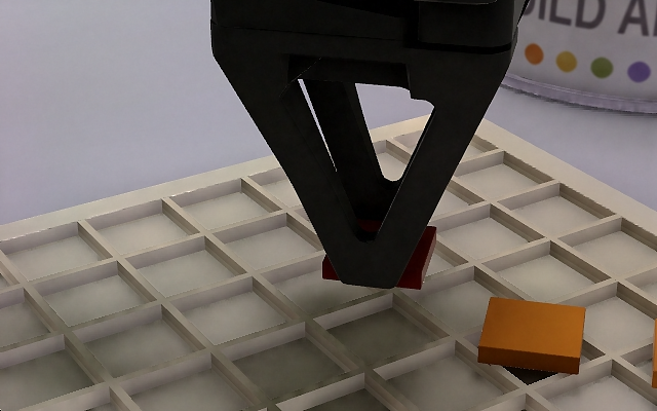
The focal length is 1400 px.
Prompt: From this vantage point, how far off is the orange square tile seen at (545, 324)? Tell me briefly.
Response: Around 14.4 inches.

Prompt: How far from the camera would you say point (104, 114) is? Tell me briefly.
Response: Estimated at 20.6 inches.

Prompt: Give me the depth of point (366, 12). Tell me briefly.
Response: I'd say 11.9 inches.

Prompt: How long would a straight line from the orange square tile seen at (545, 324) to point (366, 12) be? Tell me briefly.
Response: About 4.3 inches, straight-line.

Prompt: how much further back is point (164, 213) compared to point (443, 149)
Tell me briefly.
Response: About 4.9 inches.

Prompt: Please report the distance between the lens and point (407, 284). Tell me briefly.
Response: Somewhere near 14.0 inches.

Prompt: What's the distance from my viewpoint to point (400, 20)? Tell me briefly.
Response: 11.8 inches from the camera.

